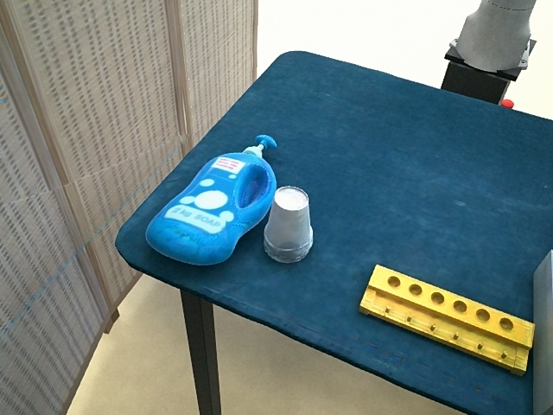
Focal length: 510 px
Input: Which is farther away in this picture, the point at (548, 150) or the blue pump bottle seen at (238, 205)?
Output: the point at (548, 150)
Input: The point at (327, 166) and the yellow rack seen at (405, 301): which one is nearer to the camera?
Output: the yellow rack seen at (405, 301)
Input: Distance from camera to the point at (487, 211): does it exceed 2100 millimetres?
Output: no
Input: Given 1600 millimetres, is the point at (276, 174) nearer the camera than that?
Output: yes
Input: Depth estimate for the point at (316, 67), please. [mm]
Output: 1165 millimetres
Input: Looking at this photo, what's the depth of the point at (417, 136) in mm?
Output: 1005 millimetres
